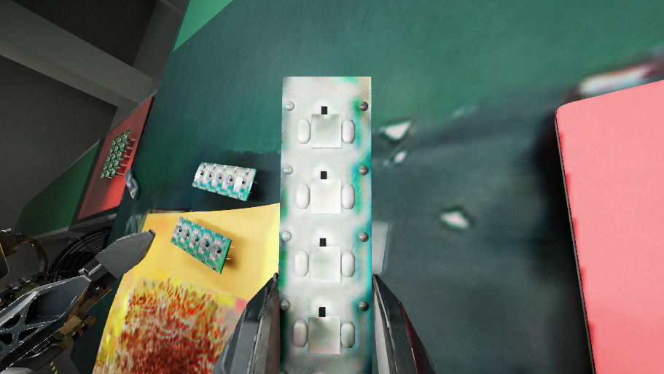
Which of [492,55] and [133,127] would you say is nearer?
[492,55]

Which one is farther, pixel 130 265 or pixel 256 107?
pixel 256 107

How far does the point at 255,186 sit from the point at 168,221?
0.794 ft

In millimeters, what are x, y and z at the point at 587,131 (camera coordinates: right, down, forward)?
(150, -32, 163)

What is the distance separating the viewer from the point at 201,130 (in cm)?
52.8

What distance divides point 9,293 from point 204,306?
0.19 meters

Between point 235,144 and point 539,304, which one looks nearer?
point 539,304

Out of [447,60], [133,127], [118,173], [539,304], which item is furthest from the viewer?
[133,127]

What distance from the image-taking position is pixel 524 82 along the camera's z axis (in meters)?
0.20

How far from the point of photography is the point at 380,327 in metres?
0.10

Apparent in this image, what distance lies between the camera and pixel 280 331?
11.4cm

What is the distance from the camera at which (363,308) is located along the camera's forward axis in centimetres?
11.4

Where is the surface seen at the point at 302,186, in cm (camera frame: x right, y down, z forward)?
(-1.3, 0.0, 12.0)

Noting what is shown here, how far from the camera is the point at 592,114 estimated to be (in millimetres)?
164

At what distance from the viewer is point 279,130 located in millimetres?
369

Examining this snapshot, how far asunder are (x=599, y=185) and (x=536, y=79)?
89 mm

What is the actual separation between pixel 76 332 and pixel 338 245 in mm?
240

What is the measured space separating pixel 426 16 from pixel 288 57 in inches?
8.24

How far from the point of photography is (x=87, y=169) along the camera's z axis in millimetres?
1285

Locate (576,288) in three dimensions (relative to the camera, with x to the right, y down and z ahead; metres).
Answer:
(0.136, 0.057, 0.152)

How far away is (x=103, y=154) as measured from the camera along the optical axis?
1.10 meters

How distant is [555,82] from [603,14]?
51 millimetres

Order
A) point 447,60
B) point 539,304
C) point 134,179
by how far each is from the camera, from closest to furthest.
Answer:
point 539,304, point 447,60, point 134,179
